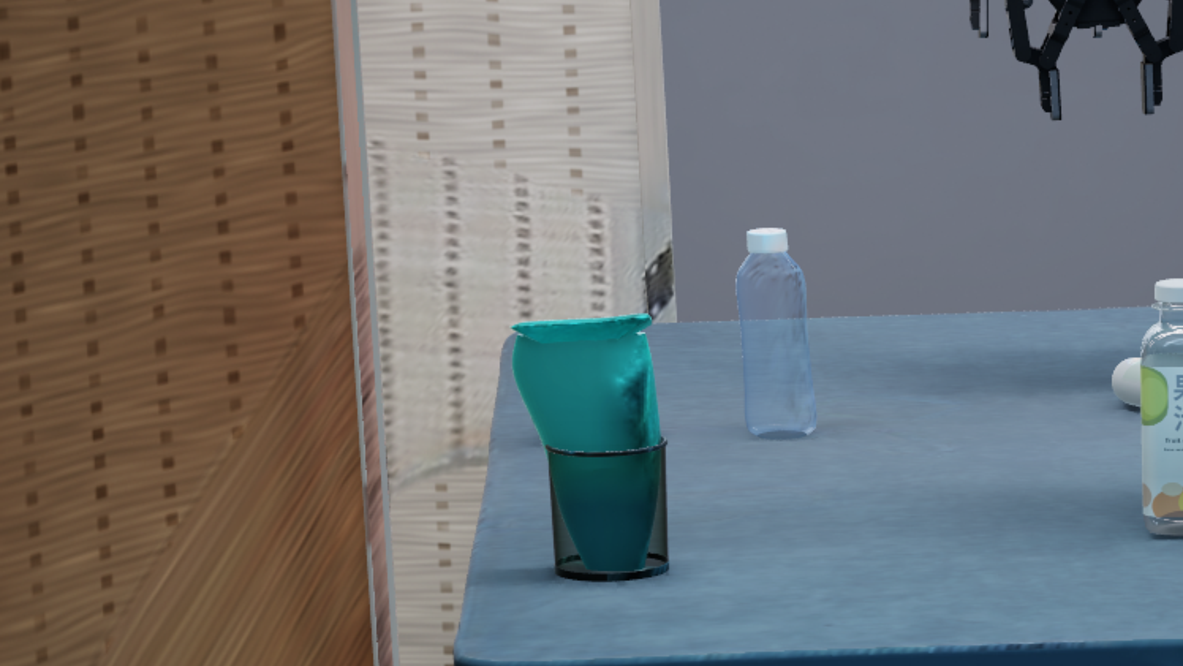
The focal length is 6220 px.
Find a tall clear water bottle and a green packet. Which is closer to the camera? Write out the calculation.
Tall clear water bottle: at (780, 309), depth ≈ 492.9 cm
Green packet: at (579, 370), depth ≈ 441.4 cm
Comparison: 441.4 < 492.9
Closer to the camera: green packet
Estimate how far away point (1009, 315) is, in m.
5.54
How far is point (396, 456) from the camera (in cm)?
568.8
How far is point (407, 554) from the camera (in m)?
5.71
